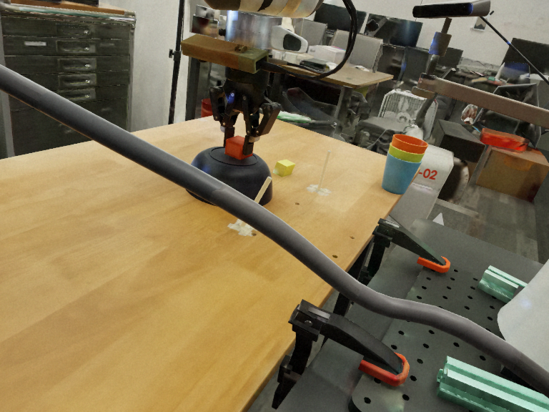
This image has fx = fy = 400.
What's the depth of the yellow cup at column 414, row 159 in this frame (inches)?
It's 33.9 inches away.
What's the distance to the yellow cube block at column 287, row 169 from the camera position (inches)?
Estimated at 33.9 inches.
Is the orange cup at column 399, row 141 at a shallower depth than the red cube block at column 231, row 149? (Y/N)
N.
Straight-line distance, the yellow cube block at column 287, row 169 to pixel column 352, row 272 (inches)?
Looks like 20.7 inches.
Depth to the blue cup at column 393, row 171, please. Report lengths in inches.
Looks like 34.8 inches.
